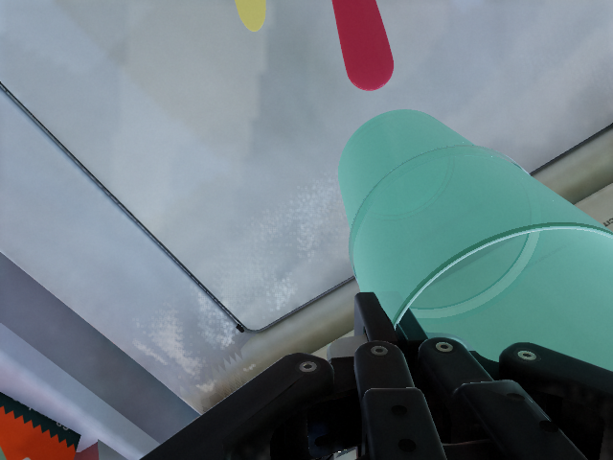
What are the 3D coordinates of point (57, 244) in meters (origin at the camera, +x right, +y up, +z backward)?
(-0.166, -0.010, -0.335)

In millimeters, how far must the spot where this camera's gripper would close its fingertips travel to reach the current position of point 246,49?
189

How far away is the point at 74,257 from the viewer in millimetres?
341

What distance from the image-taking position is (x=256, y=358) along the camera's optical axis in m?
0.397

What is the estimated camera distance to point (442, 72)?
0.309 m

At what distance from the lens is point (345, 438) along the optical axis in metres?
0.118

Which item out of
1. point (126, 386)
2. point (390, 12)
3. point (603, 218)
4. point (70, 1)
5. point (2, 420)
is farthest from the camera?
point (126, 386)

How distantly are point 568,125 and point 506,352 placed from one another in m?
0.268

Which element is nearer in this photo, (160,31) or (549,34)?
(160,31)

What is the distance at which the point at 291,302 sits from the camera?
38.1 cm

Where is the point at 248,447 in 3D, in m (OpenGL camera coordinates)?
(-0.011, -0.041, -0.095)

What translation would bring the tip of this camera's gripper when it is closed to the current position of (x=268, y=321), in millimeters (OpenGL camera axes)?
(-52, -41, -218)

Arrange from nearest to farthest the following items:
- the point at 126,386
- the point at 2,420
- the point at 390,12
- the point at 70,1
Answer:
the point at 70,1
the point at 390,12
the point at 2,420
the point at 126,386

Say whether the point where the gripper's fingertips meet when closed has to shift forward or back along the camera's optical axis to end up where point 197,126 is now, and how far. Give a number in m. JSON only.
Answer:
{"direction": "forward", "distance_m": 0.138}

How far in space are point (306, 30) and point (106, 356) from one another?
356 millimetres

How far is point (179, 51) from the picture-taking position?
285 mm

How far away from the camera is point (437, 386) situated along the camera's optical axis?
113mm

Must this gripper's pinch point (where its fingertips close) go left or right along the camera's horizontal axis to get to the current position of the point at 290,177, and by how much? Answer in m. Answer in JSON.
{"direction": "left", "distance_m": 0.034}

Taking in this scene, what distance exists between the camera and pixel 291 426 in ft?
0.380

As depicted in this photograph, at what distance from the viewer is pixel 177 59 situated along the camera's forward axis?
288 mm

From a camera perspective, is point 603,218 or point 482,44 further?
point 603,218

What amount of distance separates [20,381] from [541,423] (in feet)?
1.328

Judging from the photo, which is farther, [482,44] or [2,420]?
[2,420]

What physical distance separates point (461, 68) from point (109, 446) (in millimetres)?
408

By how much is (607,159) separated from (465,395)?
0.313 m

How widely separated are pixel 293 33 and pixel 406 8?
0.067 meters

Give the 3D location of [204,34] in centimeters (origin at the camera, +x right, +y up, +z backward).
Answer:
(-5.7, 11.0, -28.3)
